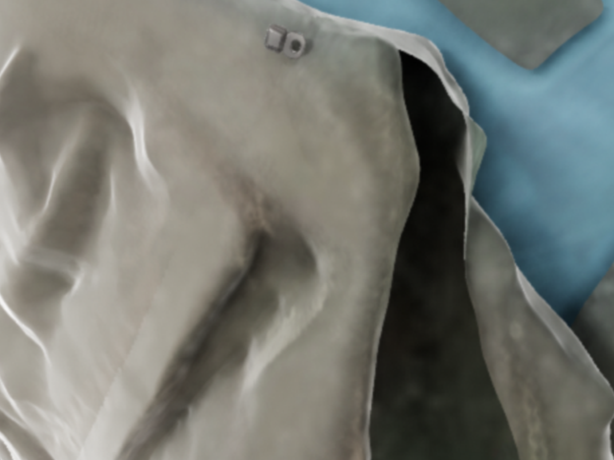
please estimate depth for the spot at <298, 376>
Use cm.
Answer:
8.8 cm
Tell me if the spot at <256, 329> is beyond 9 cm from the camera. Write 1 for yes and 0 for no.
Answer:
1
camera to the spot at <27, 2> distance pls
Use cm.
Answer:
11.4 cm
